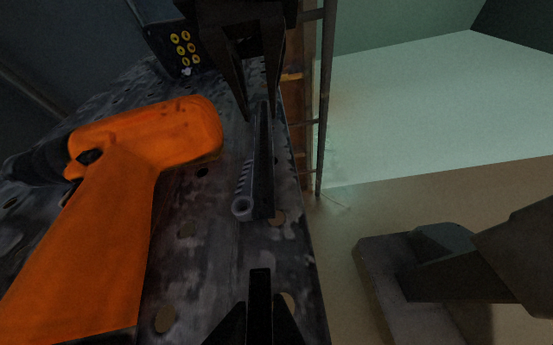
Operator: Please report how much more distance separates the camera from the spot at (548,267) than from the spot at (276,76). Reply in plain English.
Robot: Around 14.8 centimetres, I think.
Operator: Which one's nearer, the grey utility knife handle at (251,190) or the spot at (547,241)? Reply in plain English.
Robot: Going with the grey utility knife handle at (251,190).
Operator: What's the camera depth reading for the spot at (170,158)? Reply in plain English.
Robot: Close to 13.3 centimetres.
